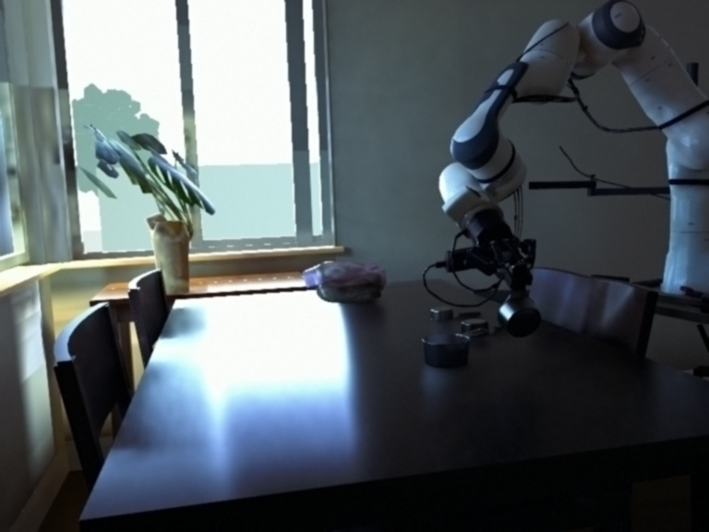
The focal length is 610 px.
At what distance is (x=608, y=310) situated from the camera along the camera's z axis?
1353 millimetres

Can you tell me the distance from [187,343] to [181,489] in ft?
2.379

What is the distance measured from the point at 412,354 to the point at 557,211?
1923 millimetres

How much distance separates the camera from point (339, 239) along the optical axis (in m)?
2.670

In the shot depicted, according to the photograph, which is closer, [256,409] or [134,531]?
[134,531]

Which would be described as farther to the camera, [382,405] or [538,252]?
[538,252]

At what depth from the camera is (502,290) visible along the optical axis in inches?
73.88

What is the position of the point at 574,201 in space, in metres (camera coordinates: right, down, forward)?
(1.040, -0.303, 2.903)

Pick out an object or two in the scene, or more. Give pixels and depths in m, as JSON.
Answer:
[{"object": "silver measuring cup", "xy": [518, 318], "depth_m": 1.088}, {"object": "chair", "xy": [101, 369], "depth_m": 1.115}]

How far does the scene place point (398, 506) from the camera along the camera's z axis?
76.7cm

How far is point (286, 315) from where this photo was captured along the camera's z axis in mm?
1659

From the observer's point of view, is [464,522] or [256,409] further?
[464,522]

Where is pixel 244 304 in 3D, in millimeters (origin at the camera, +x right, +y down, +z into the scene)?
(-334, 116, 1858)

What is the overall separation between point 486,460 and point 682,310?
0.791 meters

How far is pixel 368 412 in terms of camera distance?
2.946 feet

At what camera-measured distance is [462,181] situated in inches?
49.39

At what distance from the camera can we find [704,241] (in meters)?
1.347

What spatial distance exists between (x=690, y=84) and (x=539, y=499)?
0.930 metres
